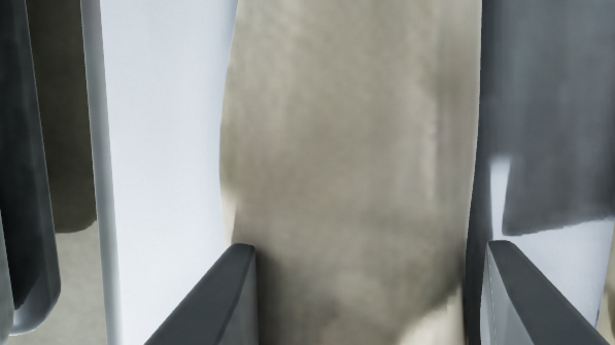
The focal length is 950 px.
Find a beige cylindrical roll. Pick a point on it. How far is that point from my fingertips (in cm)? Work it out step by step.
Where the fingertips would meet: at (371, 279), depth ≈ 11.7 cm
Beige cylindrical roll: at (378, 251), depth ≈ 10.9 cm
Ahead = object depth − fingertip depth = 10.9 − 11.7 = -0.8 cm
Right of the fingertips ≈ 0.1 cm
Down from the fingertips ≈ -0.5 cm
Straight-line distance = √(ahead² + right² + down²) = √((-0.8)² + 0.1² + (-0.5)²) = 0.9 cm
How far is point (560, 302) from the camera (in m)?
0.094
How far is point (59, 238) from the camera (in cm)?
80.7
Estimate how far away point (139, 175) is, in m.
0.123
